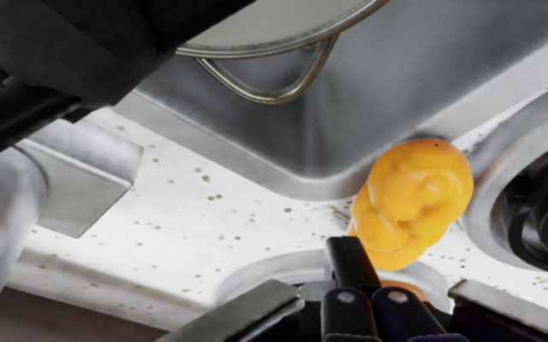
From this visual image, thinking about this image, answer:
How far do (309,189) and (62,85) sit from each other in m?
0.17

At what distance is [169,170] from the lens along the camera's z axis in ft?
0.64

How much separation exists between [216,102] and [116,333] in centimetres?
19.7

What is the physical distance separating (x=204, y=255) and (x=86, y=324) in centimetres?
10.6

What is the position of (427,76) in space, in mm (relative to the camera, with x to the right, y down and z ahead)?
(54, -33, 175)

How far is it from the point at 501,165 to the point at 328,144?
64 millimetres

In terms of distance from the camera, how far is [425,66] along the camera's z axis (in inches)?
6.98

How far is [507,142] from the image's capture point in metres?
0.17

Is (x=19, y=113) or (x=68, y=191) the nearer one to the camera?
(x=19, y=113)

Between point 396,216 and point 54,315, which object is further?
point 54,315

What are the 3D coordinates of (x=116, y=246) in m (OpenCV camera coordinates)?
(-0.077, 0.037, 0.245)

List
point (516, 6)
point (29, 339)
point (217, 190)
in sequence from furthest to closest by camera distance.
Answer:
point (29, 339) → point (217, 190) → point (516, 6)

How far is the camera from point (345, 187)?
0.20m

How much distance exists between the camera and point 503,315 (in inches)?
4.34

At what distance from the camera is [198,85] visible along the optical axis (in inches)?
6.99

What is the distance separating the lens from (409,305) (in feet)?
0.39

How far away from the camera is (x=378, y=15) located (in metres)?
0.20
